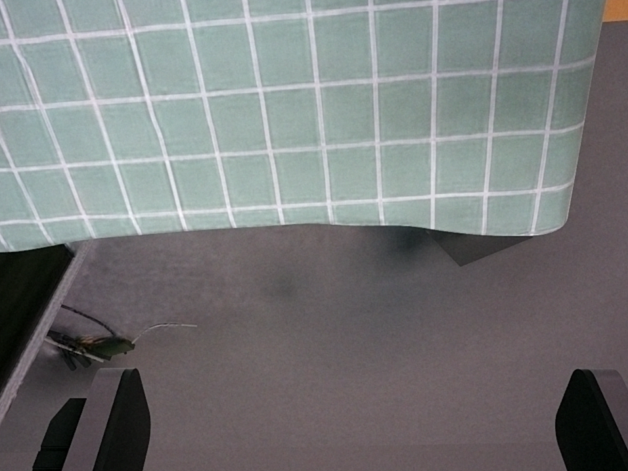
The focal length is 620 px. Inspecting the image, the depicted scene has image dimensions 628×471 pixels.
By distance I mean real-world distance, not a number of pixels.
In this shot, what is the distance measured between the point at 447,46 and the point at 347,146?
9.5 centimetres

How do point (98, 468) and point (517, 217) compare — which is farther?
point (517, 217)

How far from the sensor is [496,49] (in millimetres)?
393

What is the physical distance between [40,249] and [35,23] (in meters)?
0.69

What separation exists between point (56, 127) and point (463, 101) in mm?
282

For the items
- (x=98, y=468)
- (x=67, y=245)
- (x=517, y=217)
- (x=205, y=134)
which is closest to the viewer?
(x=98, y=468)

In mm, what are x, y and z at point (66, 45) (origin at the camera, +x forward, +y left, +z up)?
(401, 159, 122)

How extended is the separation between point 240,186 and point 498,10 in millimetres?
212

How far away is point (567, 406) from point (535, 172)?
34.9cm

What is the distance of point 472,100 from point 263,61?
14.1 cm

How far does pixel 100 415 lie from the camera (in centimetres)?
11.0

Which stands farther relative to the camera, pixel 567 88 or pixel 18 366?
pixel 18 366

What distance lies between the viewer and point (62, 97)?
16.65 inches

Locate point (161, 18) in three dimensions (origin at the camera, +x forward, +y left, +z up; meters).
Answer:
(0.389, 0.095, 0.136)

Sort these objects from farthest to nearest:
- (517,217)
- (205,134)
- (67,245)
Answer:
(67,245), (517,217), (205,134)

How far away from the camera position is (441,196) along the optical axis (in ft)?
1.52

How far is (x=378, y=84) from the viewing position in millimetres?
410

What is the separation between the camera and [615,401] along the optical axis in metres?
0.11

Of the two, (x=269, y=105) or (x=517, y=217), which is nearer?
(x=269, y=105)

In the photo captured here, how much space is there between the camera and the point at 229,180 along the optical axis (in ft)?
1.51

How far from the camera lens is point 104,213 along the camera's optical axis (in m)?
0.48

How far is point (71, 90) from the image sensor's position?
420 millimetres

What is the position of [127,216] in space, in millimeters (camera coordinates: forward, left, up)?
(484, 145, 15)
